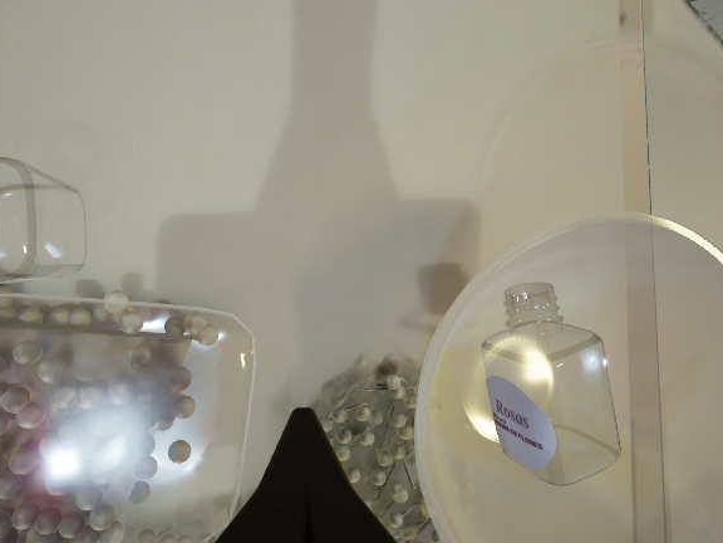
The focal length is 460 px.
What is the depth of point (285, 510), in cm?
6.6
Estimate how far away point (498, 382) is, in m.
0.148
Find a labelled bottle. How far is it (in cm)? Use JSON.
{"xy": [554, 390], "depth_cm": 13.3}
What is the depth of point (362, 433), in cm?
15.6
